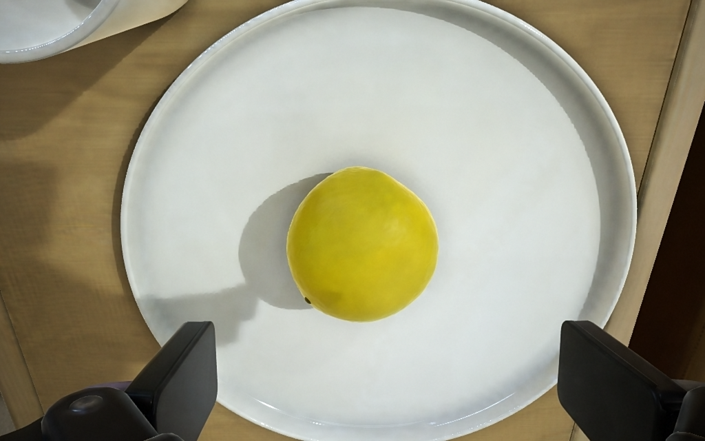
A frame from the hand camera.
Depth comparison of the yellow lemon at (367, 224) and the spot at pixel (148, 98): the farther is the spot at pixel (148, 98).
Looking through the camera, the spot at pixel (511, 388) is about 30cm away.
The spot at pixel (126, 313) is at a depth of 29cm.
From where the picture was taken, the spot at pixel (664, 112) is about 24cm away.
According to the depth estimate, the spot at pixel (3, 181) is 25cm from the camera.
